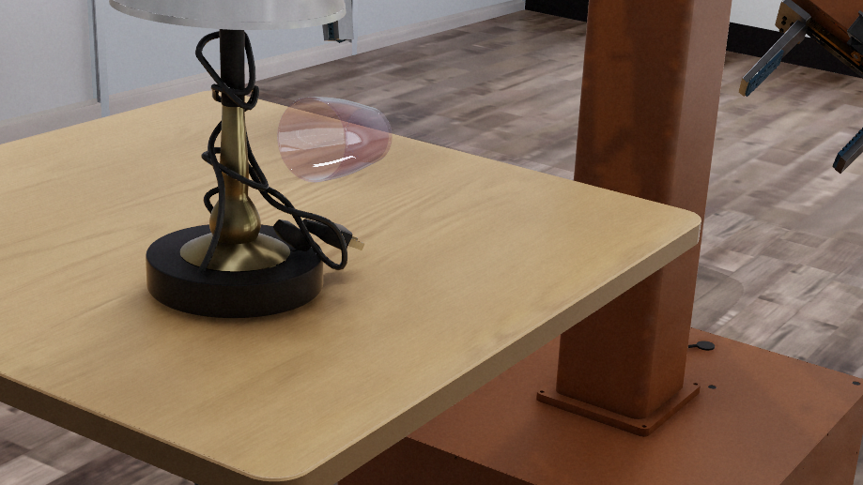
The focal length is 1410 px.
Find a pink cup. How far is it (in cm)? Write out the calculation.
Location: (345, 128)
Edges: (277, 139), (391, 139)
Apparent size = 391 − 277 = 114 px
Physical size ≈ 10.9 cm
Distance = focal length × physical size ÷ apparent size = 1410 × 10.9 ÷ 114 = 134.8 cm
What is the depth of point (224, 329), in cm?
99.8
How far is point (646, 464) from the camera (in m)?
1.800
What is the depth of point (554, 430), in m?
1.864
